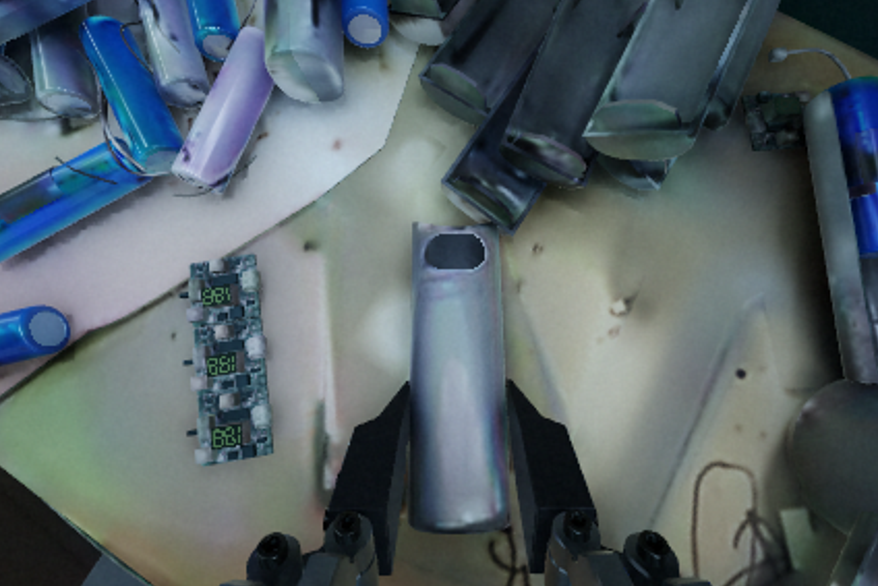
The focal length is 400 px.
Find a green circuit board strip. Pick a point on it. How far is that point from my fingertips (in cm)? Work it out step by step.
Where the fingertips would meet: pixel (457, 389), depth: about 14.3 cm
Green circuit board strip: pixel (235, 386), depth: about 14.4 cm
Ahead = object depth - fingertip depth = 14.4 - 14.3 = 0.1 cm
Right of the fingertips: about -8.1 cm
Down from the fingertips: about 0.1 cm
Straight-line distance = sqrt(ahead^2 + right^2 + down^2) = sqrt(0.1^2 + (-8.1)^2 + 0.1^2) = 8.1 cm
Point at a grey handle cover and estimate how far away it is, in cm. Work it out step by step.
Pixel: (464, 464)
Edge pixels: (459, 226), (459, 533)
Size in the image = 533 - 226 = 307 px
Real size: about 9.6 cm
Distance = focal length * real size / size in the image = 400 * 9.6 / 307 = 12.5 cm
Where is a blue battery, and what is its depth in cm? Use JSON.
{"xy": [1, 346], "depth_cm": 13.1}
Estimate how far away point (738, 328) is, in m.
0.15
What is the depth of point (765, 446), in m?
0.14
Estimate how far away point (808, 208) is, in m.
0.16
